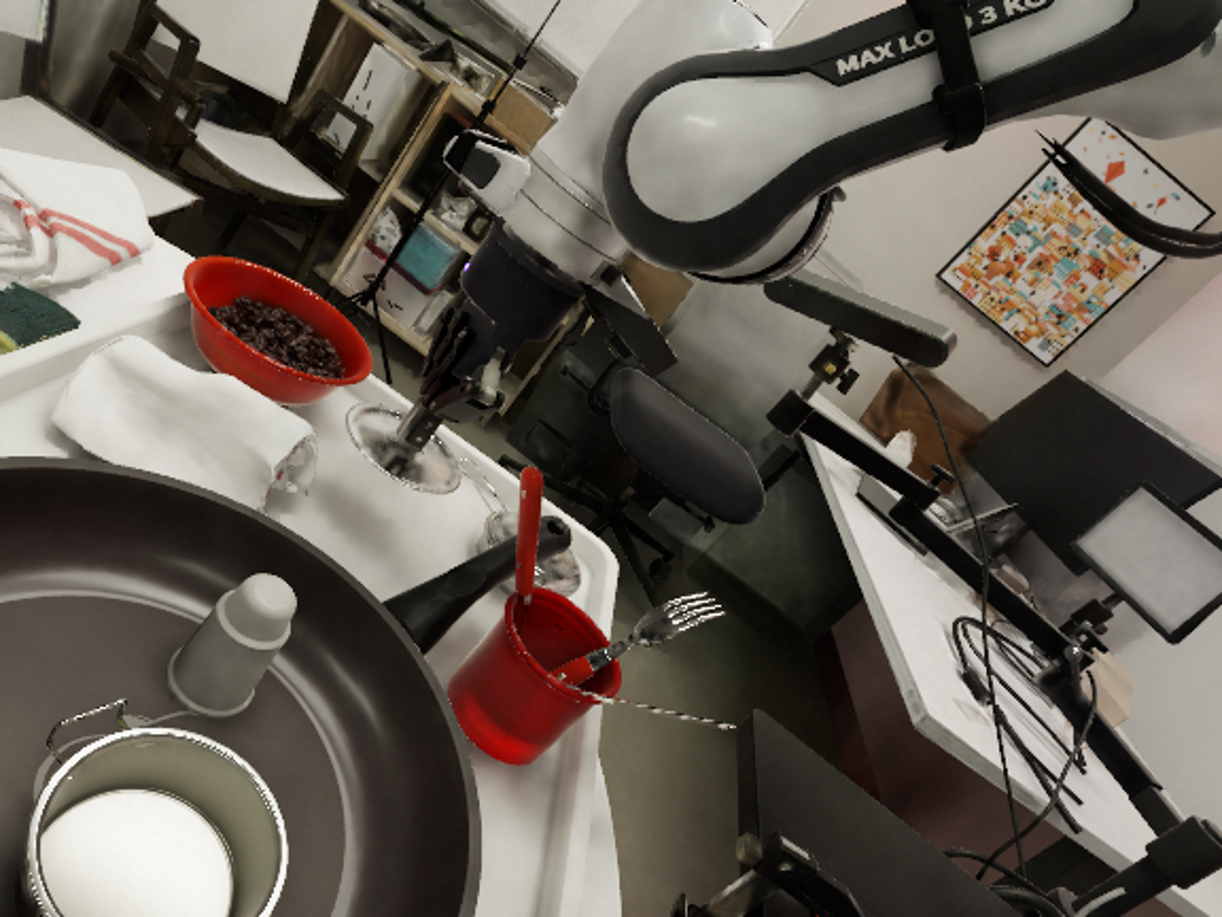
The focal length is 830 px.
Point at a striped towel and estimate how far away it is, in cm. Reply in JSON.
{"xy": [32, 219], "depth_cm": 59.2}
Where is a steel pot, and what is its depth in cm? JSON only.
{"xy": [136, 848], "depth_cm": 34.7}
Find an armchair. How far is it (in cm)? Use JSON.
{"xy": [219, 145], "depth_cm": 204.9}
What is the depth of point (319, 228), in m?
2.287
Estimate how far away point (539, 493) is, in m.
0.497
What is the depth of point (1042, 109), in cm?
35.6
